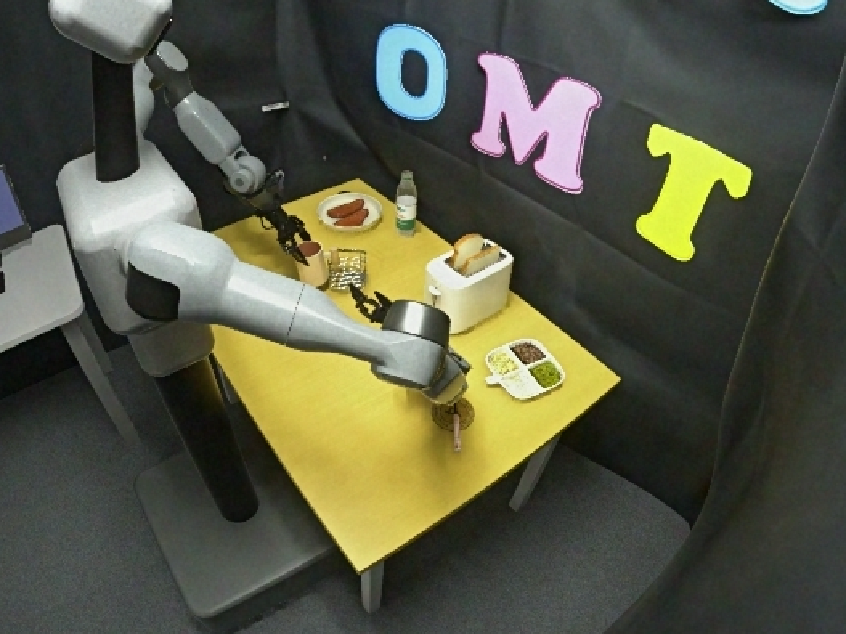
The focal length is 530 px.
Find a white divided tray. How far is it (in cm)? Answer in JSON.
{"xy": [493, 381], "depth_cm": 120.9}
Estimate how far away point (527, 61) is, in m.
1.18
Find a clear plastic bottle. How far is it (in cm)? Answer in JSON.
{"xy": [406, 195], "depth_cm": 156.4}
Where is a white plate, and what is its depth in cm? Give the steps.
Position in the image: (349, 196)
Endpoints: (318, 212), (382, 212)
Apparent size = 382 - 318 = 64 px
Real size ≈ 21.5 cm
Distance from the camera = focal length · real size / apparent size = 530 · 21.5 / 64 = 178.0 cm
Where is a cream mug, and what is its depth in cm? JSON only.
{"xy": [309, 249], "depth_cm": 146.8}
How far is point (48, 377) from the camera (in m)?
2.25
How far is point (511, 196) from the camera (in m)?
1.45
